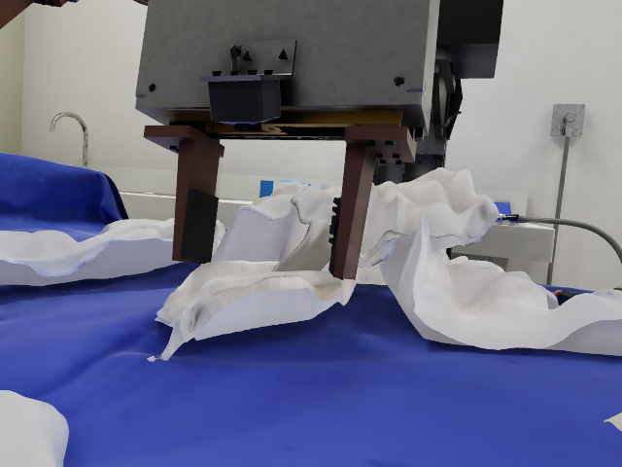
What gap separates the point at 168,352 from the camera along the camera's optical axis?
173 millimetres

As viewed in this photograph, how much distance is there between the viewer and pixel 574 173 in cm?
158.1

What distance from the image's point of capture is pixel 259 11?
0.230 meters

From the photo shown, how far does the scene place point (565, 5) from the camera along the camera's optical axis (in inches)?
61.77

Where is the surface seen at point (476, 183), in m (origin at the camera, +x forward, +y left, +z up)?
(1.680, -0.576, 0.174)

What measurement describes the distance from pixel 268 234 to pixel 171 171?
1.861 m

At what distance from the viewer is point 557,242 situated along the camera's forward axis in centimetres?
160.7

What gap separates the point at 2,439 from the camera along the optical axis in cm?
9.7

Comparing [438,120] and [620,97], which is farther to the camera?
[620,97]

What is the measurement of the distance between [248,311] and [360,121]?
0.095m

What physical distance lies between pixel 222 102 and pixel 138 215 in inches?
47.97

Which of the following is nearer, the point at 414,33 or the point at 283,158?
the point at 414,33

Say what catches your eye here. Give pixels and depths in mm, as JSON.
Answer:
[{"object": "crumpled gauze", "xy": [507, 319], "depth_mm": 249}, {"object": "long white gauze cloth", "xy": [21, 265], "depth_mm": 254}]

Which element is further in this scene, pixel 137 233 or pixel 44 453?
pixel 137 233

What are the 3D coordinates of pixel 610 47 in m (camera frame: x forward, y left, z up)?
(1.533, -0.951, 0.590)

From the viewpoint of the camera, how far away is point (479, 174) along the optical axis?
1.676m

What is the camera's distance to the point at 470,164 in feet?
5.523

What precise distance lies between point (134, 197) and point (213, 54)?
118.6 centimetres
